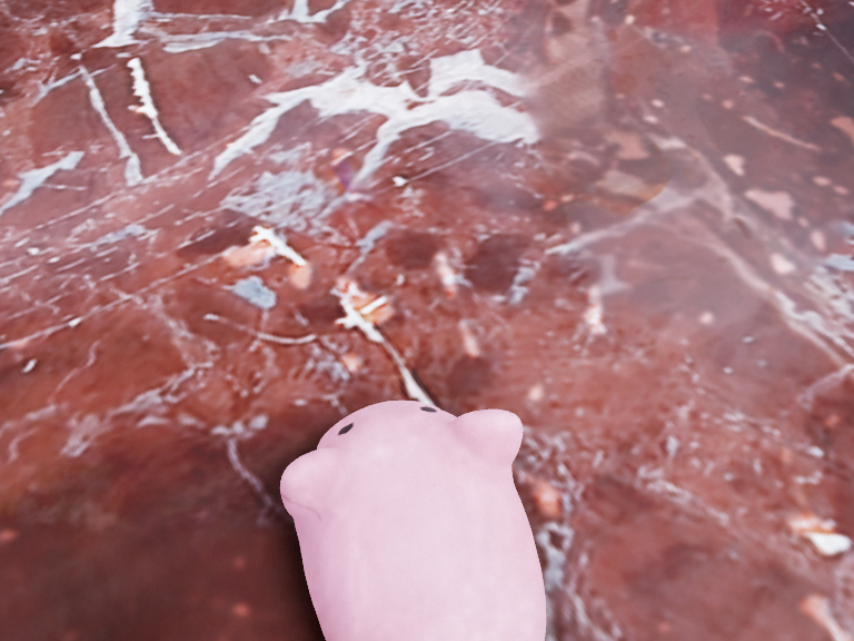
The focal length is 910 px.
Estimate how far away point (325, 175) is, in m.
0.179
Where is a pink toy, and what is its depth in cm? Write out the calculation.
Location: (446, 556)
Edge pixels: (294, 520), (528, 520)
Size in the image = 528 - 294 = 234 px
Physical size: about 3.0 cm
Depth = focal length * physical size / size in the image = 910 * 3.0 / 234 = 11.7 cm
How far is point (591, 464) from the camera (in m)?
0.144
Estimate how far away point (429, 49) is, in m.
0.201
